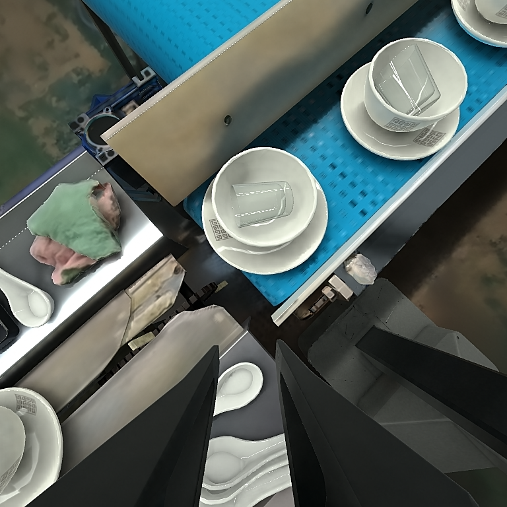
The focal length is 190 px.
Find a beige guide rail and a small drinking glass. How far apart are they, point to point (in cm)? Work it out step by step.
Beige guide rail: at (241, 72), depth ≈ 18.7 cm
Small drinking glass: at (272, 203), depth ≈ 20.5 cm
Offset across the image ≈ 12.6 cm
Depth offset = 20.5 - 18.7 = 1.8 cm
Straight-line distance = √(offset across the image² + depth offset²) = √(12.6² + 1.8²) = 12.7 cm
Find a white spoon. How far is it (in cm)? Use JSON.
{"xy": [232, 397], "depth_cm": 22.5}
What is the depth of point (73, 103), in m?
1.297
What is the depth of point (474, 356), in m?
0.681
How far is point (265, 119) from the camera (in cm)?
26.4
